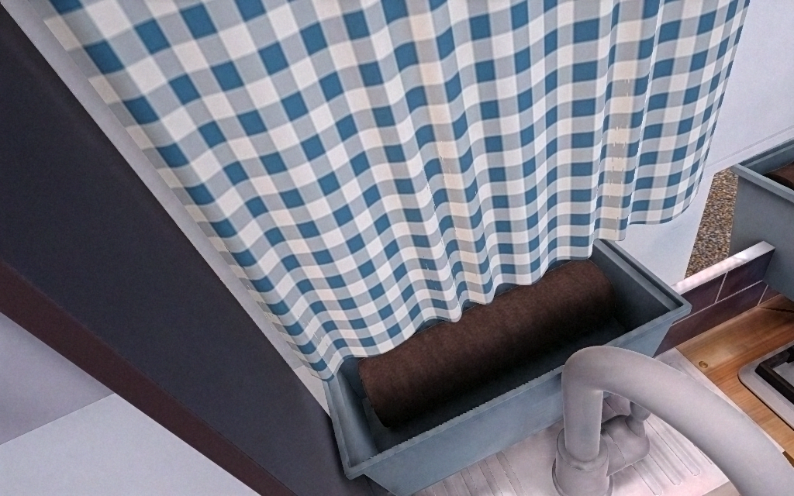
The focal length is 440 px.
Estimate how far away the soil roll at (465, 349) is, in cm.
33.9
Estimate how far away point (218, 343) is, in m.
0.179
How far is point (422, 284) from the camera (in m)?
0.255
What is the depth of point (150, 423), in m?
0.213
